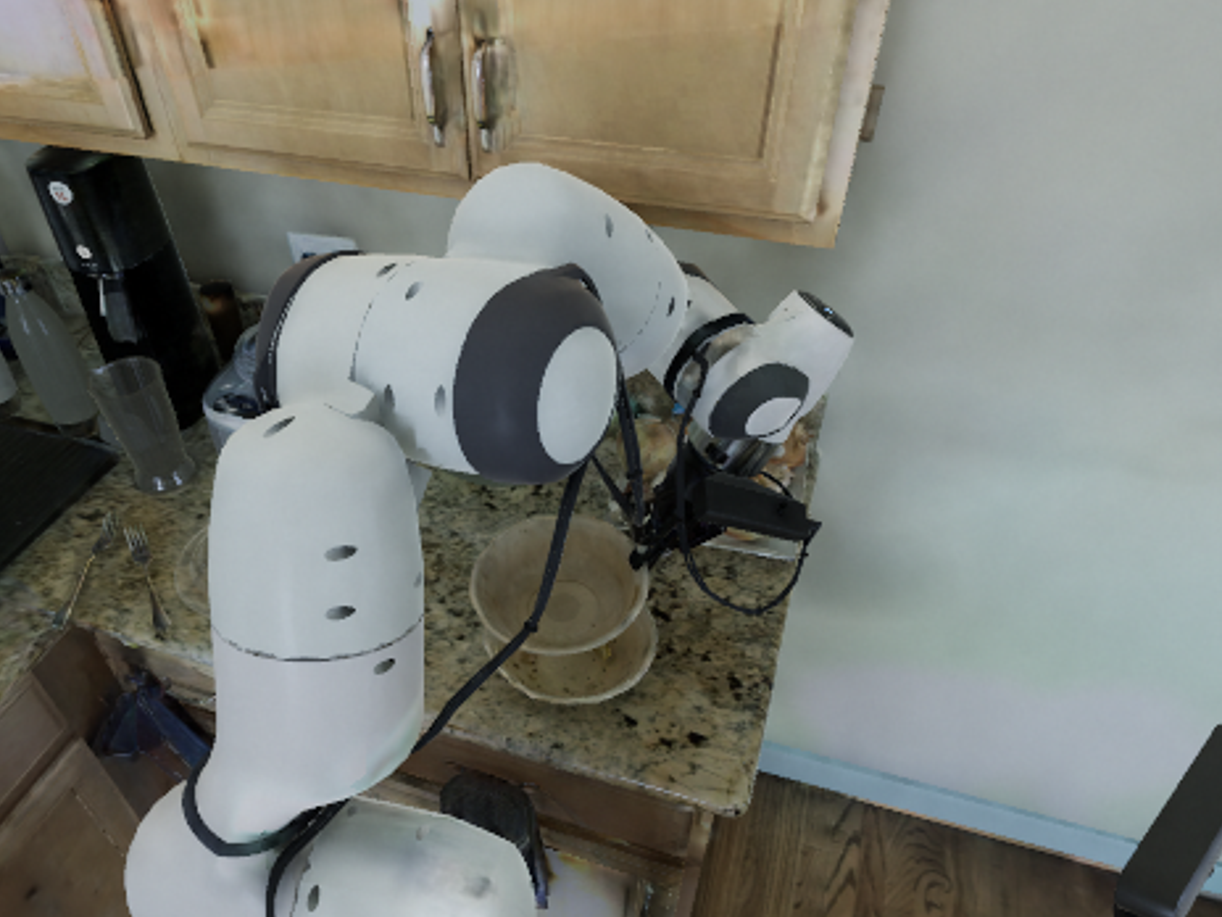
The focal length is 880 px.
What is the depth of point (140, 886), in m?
0.515
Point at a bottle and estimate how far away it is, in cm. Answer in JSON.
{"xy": [56, 354], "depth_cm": 133.2}
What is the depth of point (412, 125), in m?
0.904
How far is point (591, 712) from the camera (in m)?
1.047
